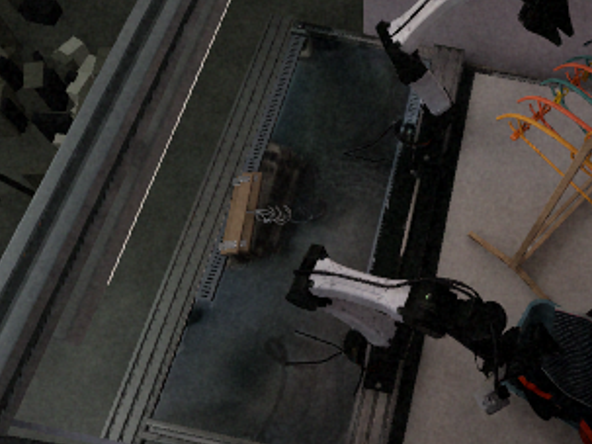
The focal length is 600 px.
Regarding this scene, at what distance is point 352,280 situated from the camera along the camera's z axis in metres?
1.05

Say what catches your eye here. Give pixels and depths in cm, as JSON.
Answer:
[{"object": "brown wooden block", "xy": [233, 249], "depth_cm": 150.6}]

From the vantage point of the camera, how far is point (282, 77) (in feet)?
5.80

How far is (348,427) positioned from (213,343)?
36.7cm

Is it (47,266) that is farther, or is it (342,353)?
(342,353)

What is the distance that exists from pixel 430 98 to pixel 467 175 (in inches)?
10.16

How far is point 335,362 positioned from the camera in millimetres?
1405

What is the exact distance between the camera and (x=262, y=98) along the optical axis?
1753mm

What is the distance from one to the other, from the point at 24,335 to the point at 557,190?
0.90 meters

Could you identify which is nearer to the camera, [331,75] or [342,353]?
[342,353]

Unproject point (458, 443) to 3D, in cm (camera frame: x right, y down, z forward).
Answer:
(35.7, 48.9, 130.0)

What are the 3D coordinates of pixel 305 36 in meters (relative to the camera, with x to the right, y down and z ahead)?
(0.032, -0.554, 1.818)

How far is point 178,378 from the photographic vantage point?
4.701ft

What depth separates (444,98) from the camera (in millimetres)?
1451

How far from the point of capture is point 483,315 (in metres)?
0.94

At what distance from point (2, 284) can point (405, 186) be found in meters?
1.21

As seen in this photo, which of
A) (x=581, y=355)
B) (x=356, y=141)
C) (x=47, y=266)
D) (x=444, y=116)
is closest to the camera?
(x=47, y=266)

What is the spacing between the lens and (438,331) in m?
0.99
